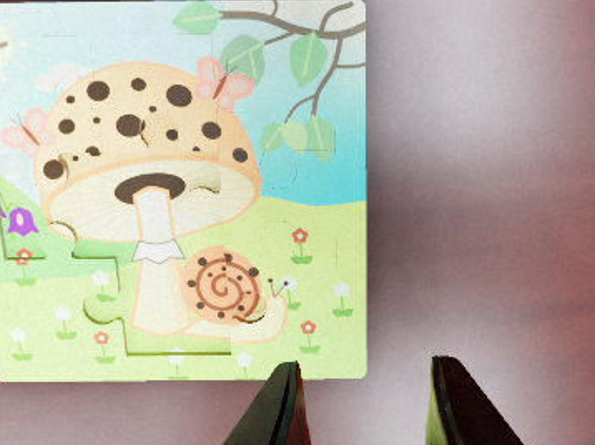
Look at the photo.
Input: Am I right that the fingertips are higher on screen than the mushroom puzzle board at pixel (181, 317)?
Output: no
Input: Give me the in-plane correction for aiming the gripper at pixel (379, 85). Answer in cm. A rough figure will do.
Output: right by 1 cm, up by 1 cm
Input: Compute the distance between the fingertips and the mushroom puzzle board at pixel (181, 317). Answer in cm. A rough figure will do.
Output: 16 cm
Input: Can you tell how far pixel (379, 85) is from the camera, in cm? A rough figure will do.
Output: 21 cm
